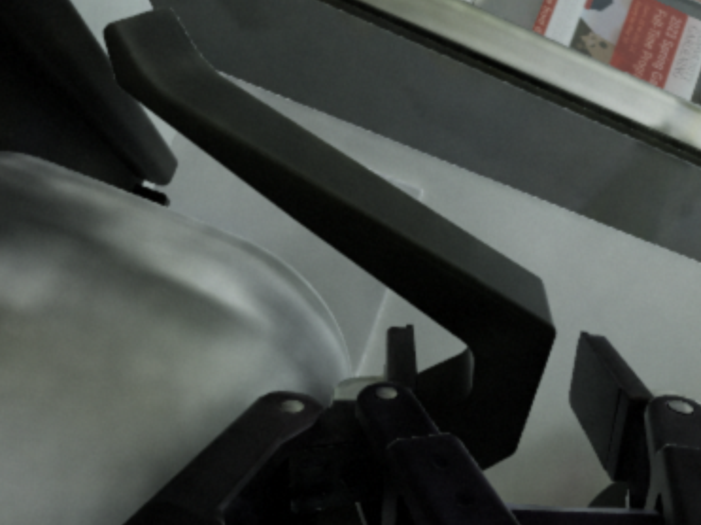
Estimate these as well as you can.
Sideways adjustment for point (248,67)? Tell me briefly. 14.8 centimetres to the left or so.
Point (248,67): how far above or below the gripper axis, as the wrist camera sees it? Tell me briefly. A correction of 8.0 centimetres up.
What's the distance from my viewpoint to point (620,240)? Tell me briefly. Roughly 39.7 centimetres from the viewpoint.
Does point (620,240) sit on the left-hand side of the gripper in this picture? Nope.
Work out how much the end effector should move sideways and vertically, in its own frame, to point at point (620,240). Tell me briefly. Shift 11.9 centimetres to the right and 2.8 centimetres down.
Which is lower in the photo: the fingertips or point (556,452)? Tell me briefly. Point (556,452) is lower in the photo.
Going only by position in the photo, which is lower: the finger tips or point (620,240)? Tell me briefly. The finger tips are lower in the photo.
